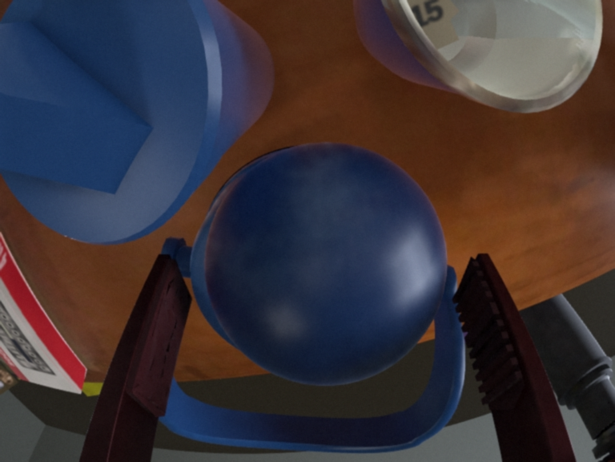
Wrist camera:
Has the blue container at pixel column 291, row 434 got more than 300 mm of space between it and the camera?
no
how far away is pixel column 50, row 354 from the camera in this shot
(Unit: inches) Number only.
8.9
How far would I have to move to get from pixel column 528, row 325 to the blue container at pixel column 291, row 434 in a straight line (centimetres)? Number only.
74.4
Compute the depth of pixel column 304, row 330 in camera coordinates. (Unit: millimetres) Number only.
73
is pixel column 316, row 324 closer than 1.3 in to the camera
no
